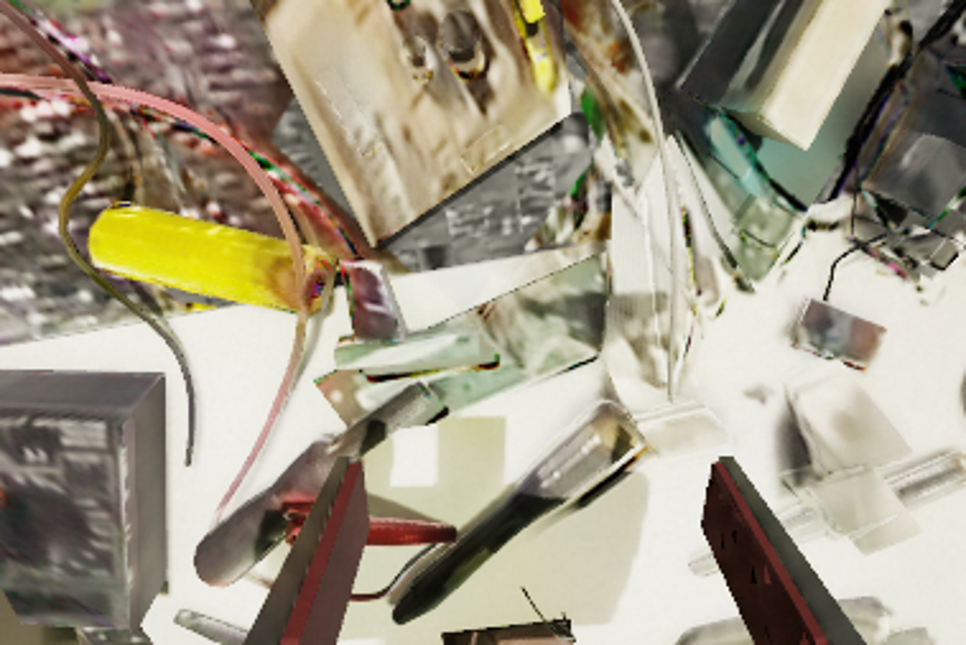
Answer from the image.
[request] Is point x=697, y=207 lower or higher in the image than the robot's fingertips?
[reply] higher
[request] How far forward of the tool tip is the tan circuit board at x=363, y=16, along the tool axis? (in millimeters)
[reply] 54
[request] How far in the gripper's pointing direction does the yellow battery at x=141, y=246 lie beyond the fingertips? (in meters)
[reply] 0.040
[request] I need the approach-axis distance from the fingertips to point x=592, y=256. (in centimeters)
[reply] 6.9
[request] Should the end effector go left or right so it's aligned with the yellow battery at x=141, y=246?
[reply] left
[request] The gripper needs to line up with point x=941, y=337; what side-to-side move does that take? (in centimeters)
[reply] right: 17.8
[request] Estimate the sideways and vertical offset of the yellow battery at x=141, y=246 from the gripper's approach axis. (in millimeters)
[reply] left: 112 / up: 53
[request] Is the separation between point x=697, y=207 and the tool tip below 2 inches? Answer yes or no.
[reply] no
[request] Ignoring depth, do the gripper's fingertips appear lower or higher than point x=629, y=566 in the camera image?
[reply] higher
